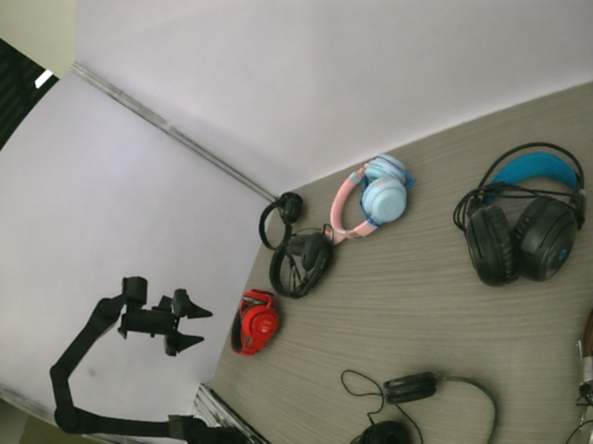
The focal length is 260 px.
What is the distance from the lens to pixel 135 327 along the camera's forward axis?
46.4 centimetres

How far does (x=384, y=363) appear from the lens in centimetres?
34.8

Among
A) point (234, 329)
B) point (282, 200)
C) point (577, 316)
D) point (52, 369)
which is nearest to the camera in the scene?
point (577, 316)

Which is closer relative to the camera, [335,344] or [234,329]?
[335,344]

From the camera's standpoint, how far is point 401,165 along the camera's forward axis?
1.573 feet

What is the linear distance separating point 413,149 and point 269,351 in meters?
0.58

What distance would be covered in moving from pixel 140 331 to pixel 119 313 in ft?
0.22

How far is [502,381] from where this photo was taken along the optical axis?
8.01 inches

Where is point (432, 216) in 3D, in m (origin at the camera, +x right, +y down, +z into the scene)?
(0.240, -0.010, 0.421)

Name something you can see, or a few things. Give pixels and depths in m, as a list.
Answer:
- red headphones (264, 321): 0.545 m
- black headphones (509, 258): 0.214 m

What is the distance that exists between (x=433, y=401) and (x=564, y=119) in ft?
1.65

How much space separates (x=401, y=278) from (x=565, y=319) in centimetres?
27.6

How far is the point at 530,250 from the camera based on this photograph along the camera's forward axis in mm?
192

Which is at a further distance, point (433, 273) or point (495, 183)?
point (433, 273)

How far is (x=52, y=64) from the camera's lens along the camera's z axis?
1.979ft

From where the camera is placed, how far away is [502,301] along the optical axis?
258mm

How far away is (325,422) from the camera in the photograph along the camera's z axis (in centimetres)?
35.4

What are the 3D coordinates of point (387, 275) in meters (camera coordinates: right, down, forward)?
(0.161, 0.095, 0.436)
